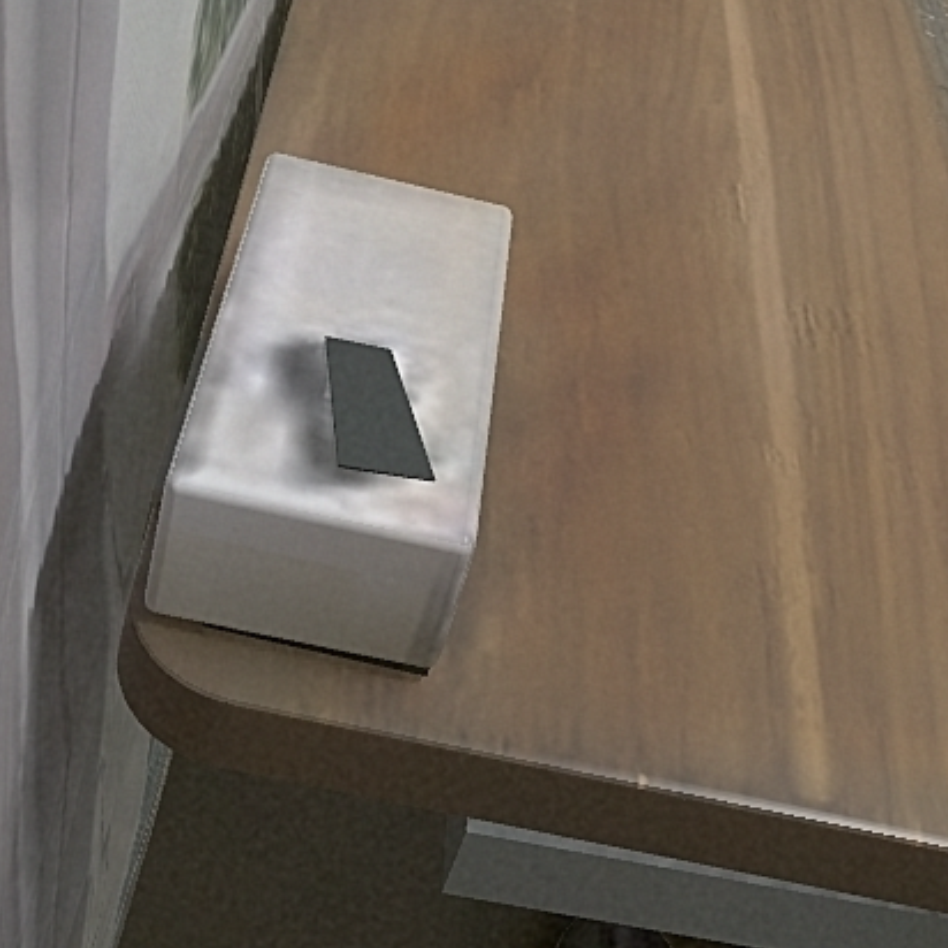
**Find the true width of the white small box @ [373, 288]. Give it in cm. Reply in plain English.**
To grasp the white small box @ [373, 288], the gripper must open about 7.0 cm.

